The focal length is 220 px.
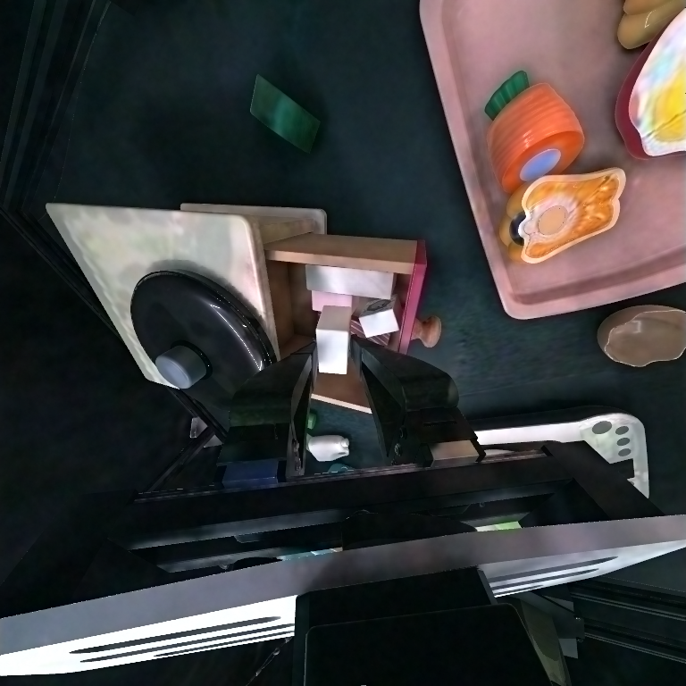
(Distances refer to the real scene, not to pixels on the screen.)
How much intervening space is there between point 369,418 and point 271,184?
0.957ft

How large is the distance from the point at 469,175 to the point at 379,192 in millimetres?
63

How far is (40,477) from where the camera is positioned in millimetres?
277

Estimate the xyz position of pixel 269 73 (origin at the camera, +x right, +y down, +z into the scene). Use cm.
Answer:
(-5.3, -19.4, 15.9)

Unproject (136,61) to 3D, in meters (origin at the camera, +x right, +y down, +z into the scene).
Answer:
(-0.168, -0.229, 0.179)

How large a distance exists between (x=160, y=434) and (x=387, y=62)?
548mm

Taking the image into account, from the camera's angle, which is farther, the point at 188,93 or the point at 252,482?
the point at 188,93

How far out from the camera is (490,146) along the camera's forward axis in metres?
0.13

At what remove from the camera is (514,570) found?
0.138 feet

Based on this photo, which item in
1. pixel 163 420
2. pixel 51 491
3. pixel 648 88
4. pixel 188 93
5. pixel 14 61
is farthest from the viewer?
pixel 163 420

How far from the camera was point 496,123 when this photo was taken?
0.396ft

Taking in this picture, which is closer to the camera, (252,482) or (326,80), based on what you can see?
(252,482)

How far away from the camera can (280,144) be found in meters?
0.18

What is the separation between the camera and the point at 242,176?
199mm

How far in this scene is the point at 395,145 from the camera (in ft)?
0.52

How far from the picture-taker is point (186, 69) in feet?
0.56

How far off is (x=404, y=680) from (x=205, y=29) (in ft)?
1.02
